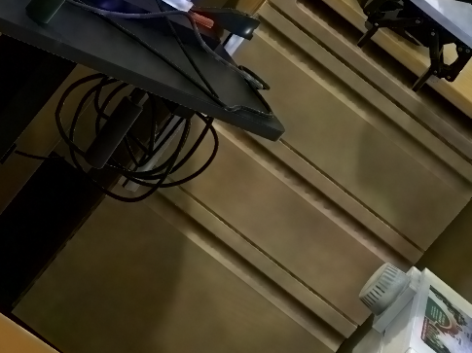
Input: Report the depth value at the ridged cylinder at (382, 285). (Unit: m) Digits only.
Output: 3.58
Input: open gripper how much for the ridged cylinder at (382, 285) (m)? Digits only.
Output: 0.06
